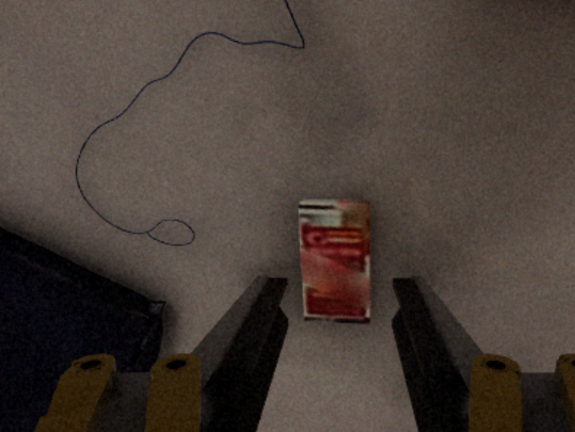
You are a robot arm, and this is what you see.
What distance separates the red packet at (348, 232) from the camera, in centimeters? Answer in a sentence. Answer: Judging by eye, the red packet at (348, 232) is 16.7 centimeters from the camera.
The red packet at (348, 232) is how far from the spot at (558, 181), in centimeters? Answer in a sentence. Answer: The spot at (558, 181) and the red packet at (348, 232) are 8.2 centimeters apart.
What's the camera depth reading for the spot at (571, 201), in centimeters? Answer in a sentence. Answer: The distance from the camera to the spot at (571, 201) comes out to 15.3 centimeters.
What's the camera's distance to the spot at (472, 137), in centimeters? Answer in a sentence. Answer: The camera is separated from the spot at (472, 137) by 14.6 centimeters.
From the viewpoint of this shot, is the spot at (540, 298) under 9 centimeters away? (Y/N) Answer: N
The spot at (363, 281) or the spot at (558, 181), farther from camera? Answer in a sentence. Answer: Measured from the camera, the farther of the spot at (363, 281) and the spot at (558, 181) is the spot at (363, 281).
